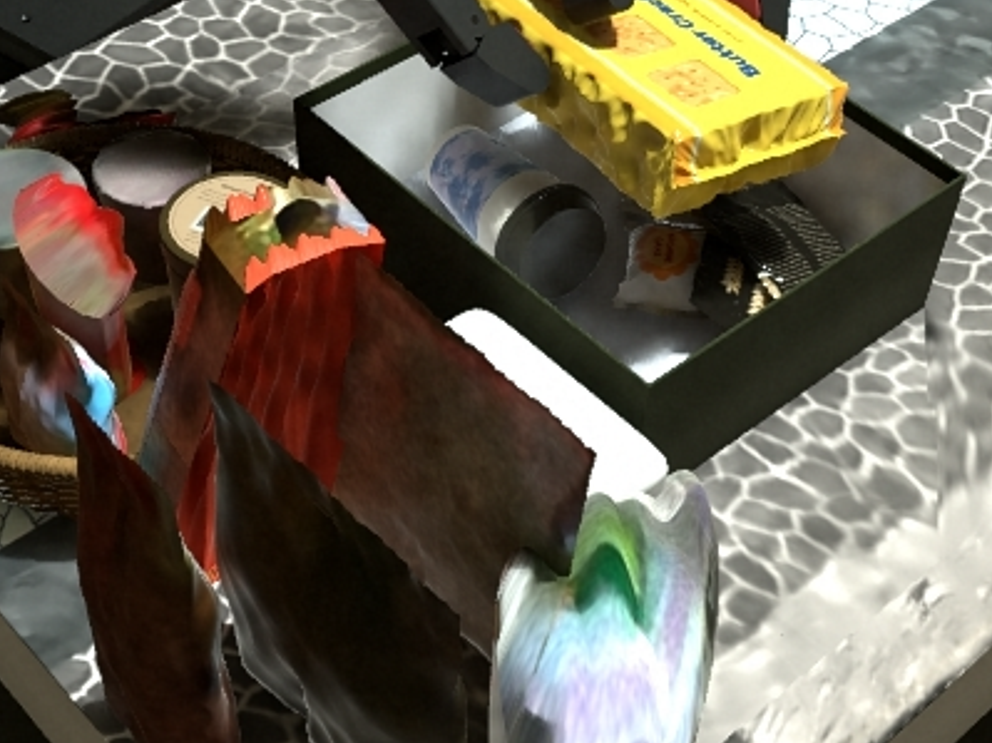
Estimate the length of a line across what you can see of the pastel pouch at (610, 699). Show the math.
True size: about 10.9 cm
Endpoints: (490, 692), (703, 706)
Size in pixels = sqrt((703 - 490)^2 + (706 - 692)^2) = 213 px
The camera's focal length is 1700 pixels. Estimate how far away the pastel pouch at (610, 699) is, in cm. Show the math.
Distance from the camera = focal length * true size / size in pixels = 1700 * 10.9 / 213 = 87.0 cm
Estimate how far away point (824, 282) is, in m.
1.041
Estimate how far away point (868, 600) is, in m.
1.026
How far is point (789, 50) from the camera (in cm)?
107.5
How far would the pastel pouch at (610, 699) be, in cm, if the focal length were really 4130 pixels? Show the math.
Distance from the camera = focal length * true size / size in pixels = 4130 * 10.9 / 213 = 211.3 cm
